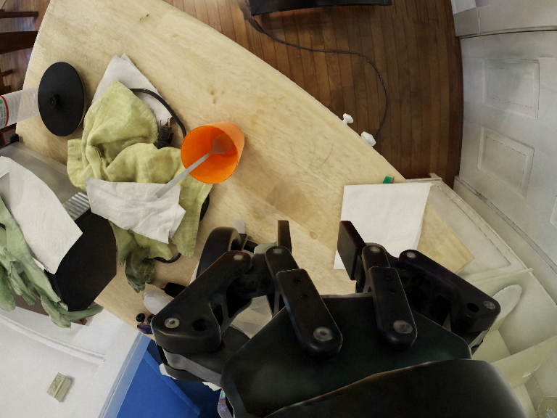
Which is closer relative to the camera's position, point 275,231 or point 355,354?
point 355,354

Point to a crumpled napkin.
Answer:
[127,197]

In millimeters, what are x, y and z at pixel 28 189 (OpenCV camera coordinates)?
(-362, -29, 264)

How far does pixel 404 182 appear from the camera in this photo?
0.399 m

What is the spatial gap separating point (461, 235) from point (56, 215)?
110.1 cm

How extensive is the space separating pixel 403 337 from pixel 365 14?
1.349 metres

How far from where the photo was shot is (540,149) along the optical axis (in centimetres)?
60.5

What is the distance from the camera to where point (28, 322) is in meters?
1.016

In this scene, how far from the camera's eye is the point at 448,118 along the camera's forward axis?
1.143 meters

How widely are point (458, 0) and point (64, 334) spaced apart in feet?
8.564

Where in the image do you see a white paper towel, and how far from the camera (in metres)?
(46, 231), 0.263 metres

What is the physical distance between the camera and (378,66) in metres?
1.075

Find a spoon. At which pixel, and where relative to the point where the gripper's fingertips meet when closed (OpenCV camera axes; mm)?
(223, 139), offset (-101, -116, 197)

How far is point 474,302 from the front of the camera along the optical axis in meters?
0.082

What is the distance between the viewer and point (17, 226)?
0.823 feet

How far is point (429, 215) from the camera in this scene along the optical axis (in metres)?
0.419

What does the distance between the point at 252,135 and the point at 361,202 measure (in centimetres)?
20.1

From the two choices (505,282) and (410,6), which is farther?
(410,6)

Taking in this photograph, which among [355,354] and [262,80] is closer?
[355,354]

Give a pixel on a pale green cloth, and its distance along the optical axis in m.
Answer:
(20, 271), 0.288 m

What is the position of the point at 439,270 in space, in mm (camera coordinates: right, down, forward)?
(75, 29, 106)
